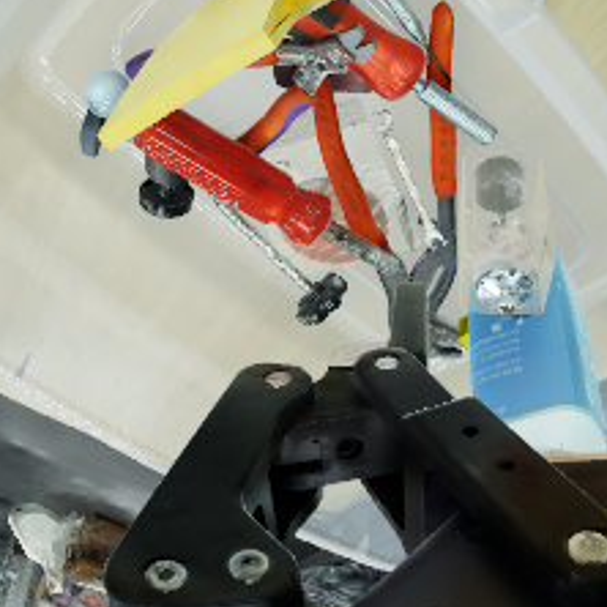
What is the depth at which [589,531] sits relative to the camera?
0.07 m

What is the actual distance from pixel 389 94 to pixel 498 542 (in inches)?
9.20

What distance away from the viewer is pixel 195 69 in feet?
0.66

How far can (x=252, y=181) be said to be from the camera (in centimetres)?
31.7

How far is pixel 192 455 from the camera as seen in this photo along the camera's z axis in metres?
0.10

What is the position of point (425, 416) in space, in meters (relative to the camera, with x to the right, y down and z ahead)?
(0.017, 0.017, 0.098)

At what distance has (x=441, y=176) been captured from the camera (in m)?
0.33

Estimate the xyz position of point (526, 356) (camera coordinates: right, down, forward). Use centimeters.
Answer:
(10.7, 2.8, 32.4)

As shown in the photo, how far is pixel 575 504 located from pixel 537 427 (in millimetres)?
238

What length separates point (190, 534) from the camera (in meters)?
0.09

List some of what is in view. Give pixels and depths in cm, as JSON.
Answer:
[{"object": "large pliers", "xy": [345, 173], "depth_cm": 33.1}]

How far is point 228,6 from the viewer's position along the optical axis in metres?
0.23

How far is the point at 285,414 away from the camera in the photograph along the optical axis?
0.11 metres
